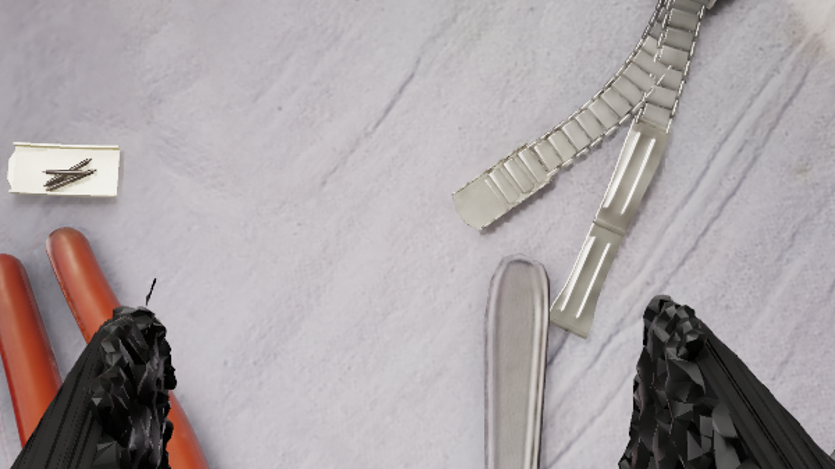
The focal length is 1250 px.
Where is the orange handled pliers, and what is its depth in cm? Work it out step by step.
Position in the image: (36, 394)
Edges: (0, 353), (49, 341)
Size in the image = √((49 − 0)² + (353 − 341)²) = 50 px
Physical size ≈ 1.3 cm
Depth = focal length × physical size / size in the image = 1250 × 1.3 / 50 = 32.5 cm
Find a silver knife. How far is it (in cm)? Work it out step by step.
Position in the image: (504, 439)
Edges: (484, 416), (542, 416)
Size in the image = 542 − 484 = 58 px
Physical size ≈ 1.5 cm
Depth = focal length × physical size / size in the image = 1250 × 1.5 / 58 = 32.3 cm
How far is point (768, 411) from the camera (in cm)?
9.4
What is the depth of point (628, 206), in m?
0.338
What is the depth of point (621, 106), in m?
0.346
